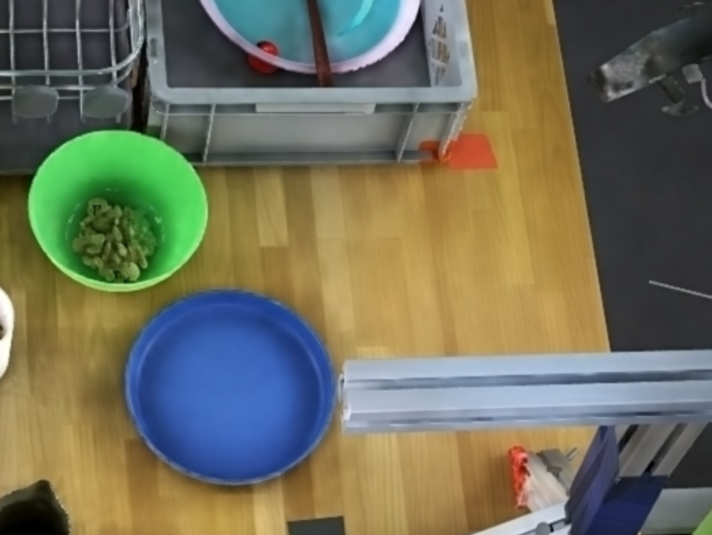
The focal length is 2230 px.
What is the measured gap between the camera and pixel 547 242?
209.6 cm

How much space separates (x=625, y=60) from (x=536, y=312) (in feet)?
1.073

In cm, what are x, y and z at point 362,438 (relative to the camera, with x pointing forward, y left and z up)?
(197.5, -0.6, -15.2)

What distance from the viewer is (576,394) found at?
4.998 ft

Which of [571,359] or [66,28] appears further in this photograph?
[66,28]

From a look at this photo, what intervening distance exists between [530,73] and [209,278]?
0.396 meters

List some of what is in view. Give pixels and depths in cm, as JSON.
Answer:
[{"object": "blue dish", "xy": [209, 409], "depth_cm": 196.2}, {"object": "grey dish rack", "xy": [41, 97], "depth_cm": 194.1}, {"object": "bright green bowl", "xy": [97, 163], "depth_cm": 202.3}]

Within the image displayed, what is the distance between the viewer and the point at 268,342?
2.001 metres

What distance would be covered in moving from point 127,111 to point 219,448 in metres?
0.337

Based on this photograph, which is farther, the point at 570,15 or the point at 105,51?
the point at 570,15

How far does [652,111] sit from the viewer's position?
310.1cm

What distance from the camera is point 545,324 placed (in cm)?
205.5

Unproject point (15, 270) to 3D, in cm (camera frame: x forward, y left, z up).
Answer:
(200.0, 30.5, -0.2)

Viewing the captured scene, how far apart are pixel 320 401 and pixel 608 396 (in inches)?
19.64

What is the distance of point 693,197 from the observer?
3046 mm

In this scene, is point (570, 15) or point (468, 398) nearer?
point (468, 398)

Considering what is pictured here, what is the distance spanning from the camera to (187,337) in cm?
199.1

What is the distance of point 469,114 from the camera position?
7.051 feet
